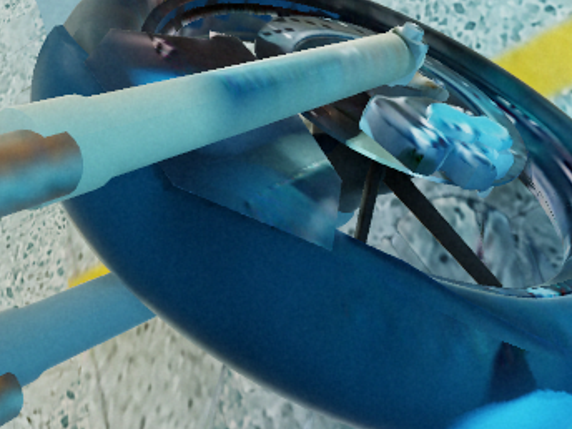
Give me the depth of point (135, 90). 39.7 cm.
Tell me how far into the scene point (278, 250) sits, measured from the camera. 44.1 cm.
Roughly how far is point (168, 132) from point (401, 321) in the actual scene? 17.1 cm.
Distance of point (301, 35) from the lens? 69.9 cm.
